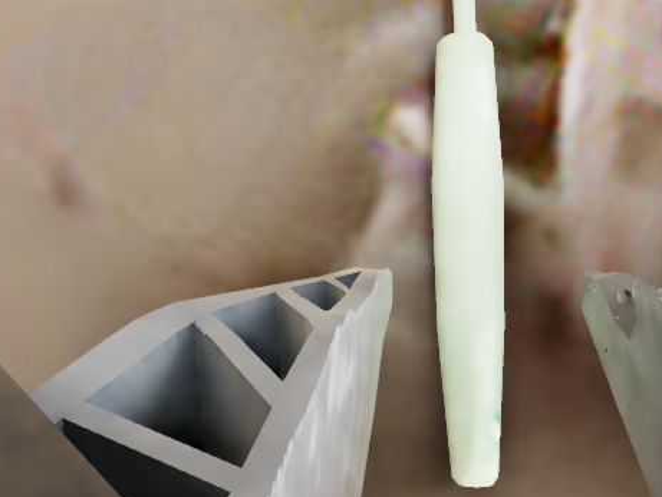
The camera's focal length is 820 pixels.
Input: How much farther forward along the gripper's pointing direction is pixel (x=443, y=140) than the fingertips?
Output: around 2.0 cm
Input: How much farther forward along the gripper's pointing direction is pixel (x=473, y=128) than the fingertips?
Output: around 1.9 cm
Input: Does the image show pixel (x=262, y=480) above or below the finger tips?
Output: below
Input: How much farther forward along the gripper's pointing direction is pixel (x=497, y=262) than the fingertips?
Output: around 1.3 cm
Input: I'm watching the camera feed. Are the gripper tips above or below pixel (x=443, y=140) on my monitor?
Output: below
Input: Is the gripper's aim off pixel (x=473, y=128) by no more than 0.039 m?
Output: yes
